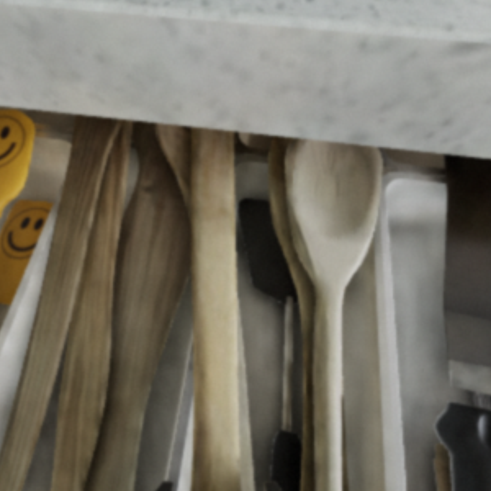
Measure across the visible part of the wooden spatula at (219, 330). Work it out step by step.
Actual size ≈ 1.9 cm
Endpoints: (193, 330), (237, 330)
Apparent size = 237 − 193 = 44 px
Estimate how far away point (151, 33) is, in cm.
7.9
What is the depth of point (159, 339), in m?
0.16
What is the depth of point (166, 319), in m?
0.17
